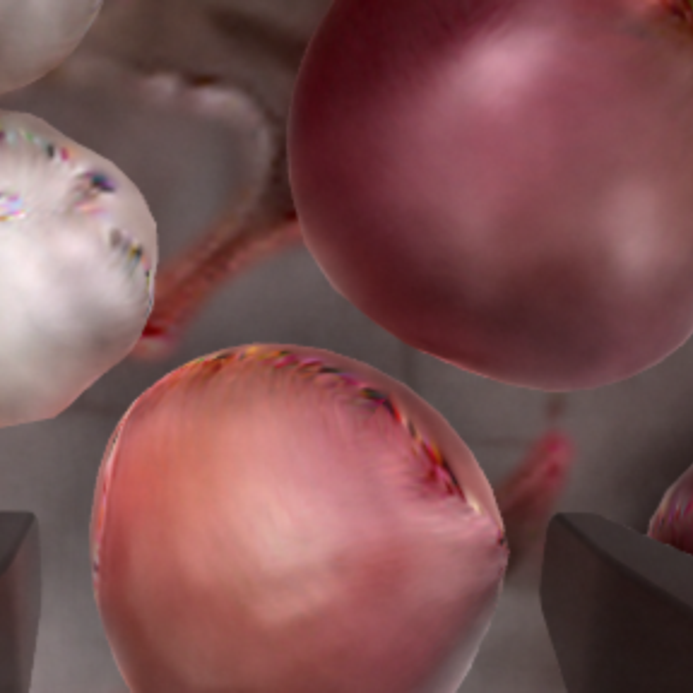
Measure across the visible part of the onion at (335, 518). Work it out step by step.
Real size ≈ 3.6 cm
Edge pixels: (91, 518), (499, 518)
Size in pixels = 499 - 91 = 408 px
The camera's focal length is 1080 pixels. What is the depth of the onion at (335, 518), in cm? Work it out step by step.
Distance = focal length · real size / size in pixels = 1080 · 3.6 / 408 = 9.5 cm
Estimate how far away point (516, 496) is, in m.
0.133
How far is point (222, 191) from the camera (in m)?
0.113
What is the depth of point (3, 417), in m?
0.097
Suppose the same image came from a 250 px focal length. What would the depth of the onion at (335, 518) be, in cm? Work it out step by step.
Distance = focal length · real size / size in pixels = 250 · 3.6 / 408 = 2.2 cm
